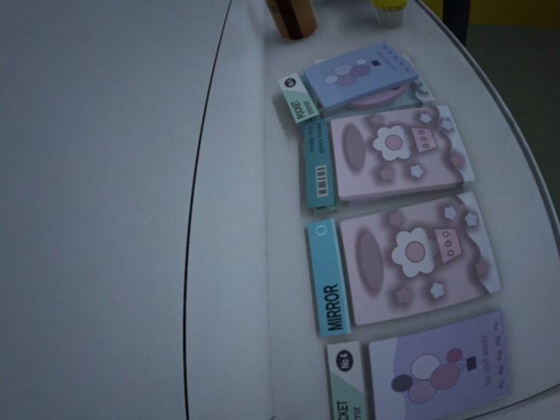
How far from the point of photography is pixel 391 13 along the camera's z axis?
284 mm

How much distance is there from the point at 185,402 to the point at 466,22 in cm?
81.7

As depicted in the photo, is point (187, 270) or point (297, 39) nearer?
point (187, 270)

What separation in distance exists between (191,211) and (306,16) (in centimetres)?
34.2

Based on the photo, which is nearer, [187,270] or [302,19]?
[187,270]

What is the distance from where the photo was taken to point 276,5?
0.30 m

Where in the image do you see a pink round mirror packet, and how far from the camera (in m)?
(413, 93), 0.233 m

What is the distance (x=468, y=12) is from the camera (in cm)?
40.6

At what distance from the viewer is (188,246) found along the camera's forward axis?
0.440ft

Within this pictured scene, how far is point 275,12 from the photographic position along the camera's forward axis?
31.2cm

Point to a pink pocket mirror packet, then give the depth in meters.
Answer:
[375, 258], 0.198 meters

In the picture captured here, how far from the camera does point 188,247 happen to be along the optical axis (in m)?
0.13

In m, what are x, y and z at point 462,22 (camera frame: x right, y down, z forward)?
(0.447, -0.458, 0.439)

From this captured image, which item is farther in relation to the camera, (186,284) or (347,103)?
(347,103)

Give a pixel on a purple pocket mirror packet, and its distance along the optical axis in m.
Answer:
[404, 380], 0.155 m

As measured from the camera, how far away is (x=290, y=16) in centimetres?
31.4

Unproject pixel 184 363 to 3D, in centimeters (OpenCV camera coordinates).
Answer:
(-4.5, 7.3, 10.9)

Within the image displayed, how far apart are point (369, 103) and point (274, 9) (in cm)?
21.1

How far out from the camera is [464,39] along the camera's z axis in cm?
48.2

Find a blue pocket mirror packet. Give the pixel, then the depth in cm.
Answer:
(367, 61), 25.8 cm

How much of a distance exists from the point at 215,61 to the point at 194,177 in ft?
0.38
